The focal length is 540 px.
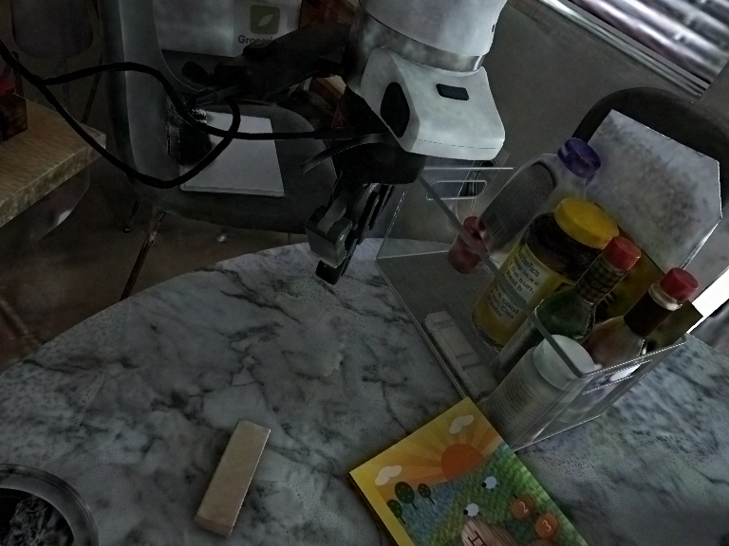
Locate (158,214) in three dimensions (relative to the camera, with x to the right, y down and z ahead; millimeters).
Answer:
(-402, -114, 1061)

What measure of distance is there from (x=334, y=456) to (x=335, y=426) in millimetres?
26

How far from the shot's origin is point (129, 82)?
1.001 meters

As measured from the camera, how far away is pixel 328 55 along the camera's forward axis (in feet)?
1.230

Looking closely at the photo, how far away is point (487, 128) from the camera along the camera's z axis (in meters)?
0.315

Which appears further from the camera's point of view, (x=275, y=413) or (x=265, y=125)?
(x=265, y=125)

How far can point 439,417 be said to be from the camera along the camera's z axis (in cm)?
45.7

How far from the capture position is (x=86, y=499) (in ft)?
1.122

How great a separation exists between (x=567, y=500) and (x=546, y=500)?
4.4 centimetres

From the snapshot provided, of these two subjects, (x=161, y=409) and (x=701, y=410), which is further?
(x=701, y=410)

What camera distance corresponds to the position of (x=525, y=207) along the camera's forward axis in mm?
540

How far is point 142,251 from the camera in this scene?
1094 millimetres

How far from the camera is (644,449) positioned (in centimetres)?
53.4

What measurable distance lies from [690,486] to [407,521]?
1.011 feet

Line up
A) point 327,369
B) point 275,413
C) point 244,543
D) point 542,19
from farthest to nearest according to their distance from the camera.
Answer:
point 542,19
point 327,369
point 275,413
point 244,543

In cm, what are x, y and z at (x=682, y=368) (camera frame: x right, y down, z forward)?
(38.1, 11.4, 65.1)

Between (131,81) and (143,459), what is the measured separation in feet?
2.848

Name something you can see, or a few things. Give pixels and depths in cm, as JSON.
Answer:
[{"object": "wooden block", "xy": [245, 454], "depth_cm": 38.1}, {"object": "clear plastic organizer", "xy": [461, 294], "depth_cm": 48.3}]
